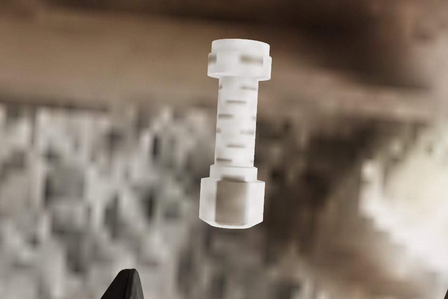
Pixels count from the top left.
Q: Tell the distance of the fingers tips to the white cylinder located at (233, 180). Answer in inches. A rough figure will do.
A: 2 in
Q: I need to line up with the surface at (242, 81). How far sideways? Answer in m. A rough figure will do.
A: 0.01 m left
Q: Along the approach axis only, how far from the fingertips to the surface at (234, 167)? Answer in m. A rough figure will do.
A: 0.05 m
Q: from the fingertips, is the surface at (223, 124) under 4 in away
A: Yes
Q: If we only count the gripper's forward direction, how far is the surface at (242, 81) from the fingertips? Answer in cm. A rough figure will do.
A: 7 cm
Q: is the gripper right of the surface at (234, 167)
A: Yes
